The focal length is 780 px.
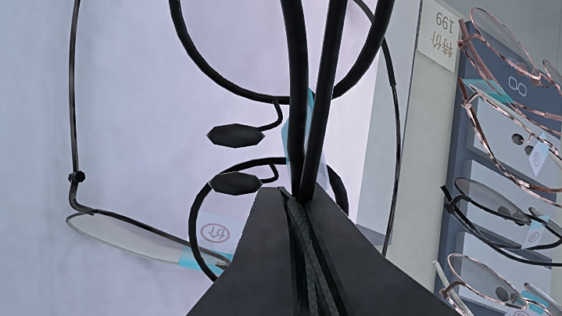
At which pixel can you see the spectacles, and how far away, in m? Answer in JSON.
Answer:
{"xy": [87, 224], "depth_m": 0.230}

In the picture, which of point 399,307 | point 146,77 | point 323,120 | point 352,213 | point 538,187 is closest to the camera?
point 399,307

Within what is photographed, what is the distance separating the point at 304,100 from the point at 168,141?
168 mm

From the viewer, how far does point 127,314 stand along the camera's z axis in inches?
10.00

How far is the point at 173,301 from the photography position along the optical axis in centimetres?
26.7

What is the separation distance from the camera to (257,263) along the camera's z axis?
99 mm

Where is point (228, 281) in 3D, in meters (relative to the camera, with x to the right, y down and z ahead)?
(-0.006, 0.015, 0.094)

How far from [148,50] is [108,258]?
0.244 feet

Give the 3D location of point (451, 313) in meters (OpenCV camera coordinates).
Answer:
(0.019, 0.017, 0.087)

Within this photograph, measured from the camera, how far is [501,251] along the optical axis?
42.6 cm

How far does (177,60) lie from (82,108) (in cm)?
4.4

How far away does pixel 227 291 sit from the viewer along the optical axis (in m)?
0.091

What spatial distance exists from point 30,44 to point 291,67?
15.8 cm

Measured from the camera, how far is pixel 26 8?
24.3 cm

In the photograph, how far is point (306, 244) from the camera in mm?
104

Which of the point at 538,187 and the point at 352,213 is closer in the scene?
the point at 352,213

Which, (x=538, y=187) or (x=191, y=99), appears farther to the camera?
(x=538, y=187)

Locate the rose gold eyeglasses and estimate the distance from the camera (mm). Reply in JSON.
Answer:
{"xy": [511, 55], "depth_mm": 418}

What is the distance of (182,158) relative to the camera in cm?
27.7
